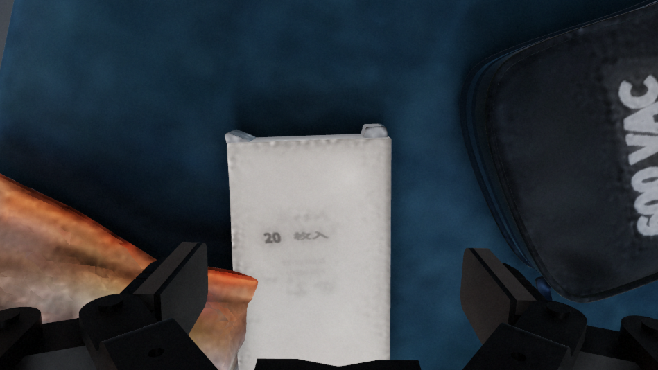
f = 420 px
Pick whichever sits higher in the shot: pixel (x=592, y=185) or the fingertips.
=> Pixel (x=592, y=185)
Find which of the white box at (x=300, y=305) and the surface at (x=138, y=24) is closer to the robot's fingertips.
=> The white box
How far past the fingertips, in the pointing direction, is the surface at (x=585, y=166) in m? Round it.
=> 0.04 m
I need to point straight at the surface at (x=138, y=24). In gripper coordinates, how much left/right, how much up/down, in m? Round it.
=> 0.09 m left, 0.09 m up
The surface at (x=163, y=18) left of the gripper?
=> Yes
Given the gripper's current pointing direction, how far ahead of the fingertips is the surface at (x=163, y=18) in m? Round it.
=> 0.08 m
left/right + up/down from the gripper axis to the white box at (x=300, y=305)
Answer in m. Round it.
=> 0.02 m left, 0.04 m down
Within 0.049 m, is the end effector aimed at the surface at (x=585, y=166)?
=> No
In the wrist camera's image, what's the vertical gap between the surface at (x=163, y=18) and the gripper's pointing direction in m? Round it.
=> 0.09 m up
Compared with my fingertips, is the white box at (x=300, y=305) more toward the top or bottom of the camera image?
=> Bottom
